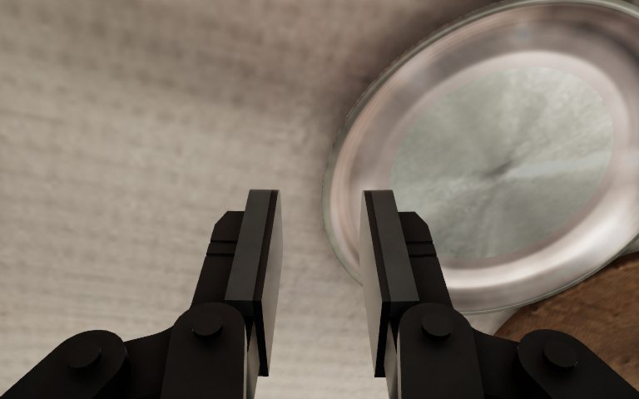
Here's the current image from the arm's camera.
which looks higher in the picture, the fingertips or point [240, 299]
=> The fingertips.
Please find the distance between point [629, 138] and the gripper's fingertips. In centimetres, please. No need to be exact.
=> Around 15 cm.
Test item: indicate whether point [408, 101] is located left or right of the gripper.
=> Right.
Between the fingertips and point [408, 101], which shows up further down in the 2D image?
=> The fingertips.
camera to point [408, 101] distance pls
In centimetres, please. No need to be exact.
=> Around 18 cm.
